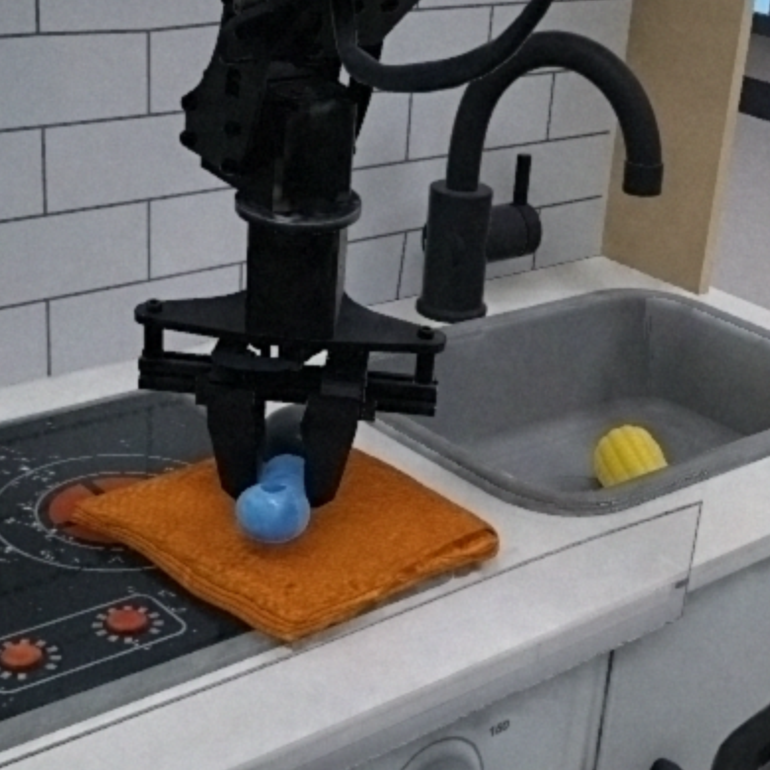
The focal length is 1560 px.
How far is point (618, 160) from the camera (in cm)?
87.4
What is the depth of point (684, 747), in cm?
63.9
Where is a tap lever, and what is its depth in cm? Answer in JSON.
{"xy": [524, 174], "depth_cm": 79.1}
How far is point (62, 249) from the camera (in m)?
0.659
